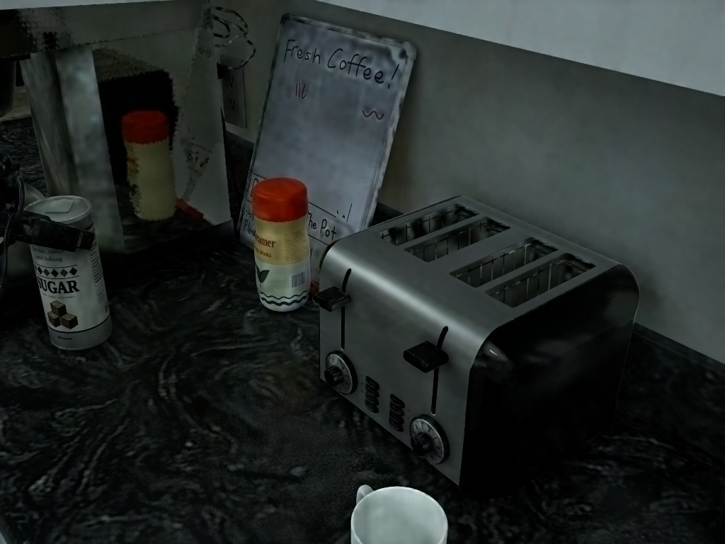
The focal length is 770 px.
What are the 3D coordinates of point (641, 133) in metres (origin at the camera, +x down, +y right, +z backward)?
(-0.140, 0.282, -0.779)

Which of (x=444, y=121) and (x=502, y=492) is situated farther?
(x=444, y=121)

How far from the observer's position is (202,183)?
1143mm

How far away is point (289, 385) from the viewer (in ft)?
3.00

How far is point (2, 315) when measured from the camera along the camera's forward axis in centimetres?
101.3

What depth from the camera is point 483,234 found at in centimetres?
89.8

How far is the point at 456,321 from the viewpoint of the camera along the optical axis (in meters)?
0.70

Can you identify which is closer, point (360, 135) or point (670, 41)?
point (670, 41)

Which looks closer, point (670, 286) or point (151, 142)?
point (670, 286)

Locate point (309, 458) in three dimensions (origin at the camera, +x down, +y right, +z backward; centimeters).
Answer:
(19.5, -5.6, -80.6)

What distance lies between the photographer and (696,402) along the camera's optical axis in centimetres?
80.6

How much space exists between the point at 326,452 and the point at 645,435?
349 mm

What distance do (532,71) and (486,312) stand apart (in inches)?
12.14

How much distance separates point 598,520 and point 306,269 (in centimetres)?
49.0

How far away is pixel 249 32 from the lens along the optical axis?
125.3cm

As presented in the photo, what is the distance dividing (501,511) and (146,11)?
0.74 m

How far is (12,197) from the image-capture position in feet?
3.37
